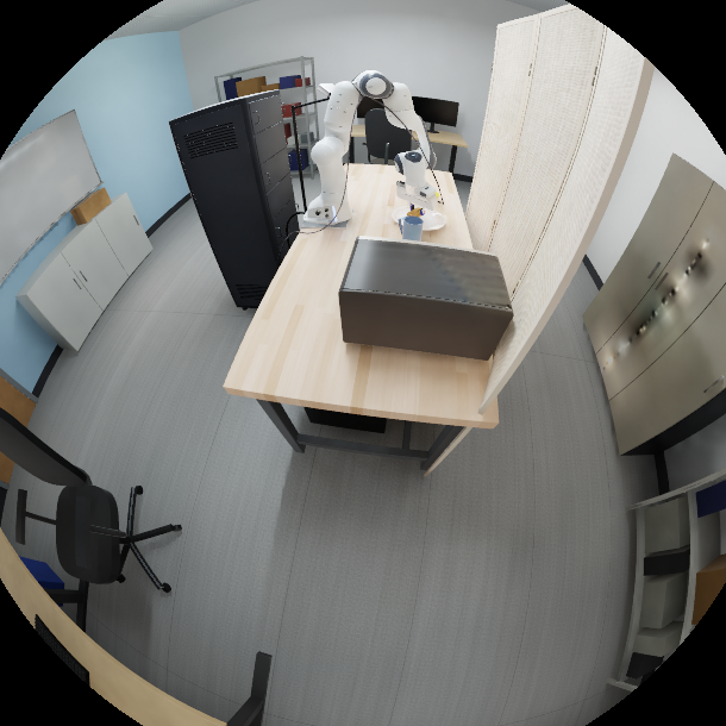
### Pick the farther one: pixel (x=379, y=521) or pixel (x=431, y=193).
Pixel (x=379, y=521)

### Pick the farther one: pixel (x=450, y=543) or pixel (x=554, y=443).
Pixel (x=554, y=443)

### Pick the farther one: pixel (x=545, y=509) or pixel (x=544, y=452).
Pixel (x=544, y=452)

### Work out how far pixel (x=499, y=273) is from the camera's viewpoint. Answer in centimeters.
About 67.9 cm

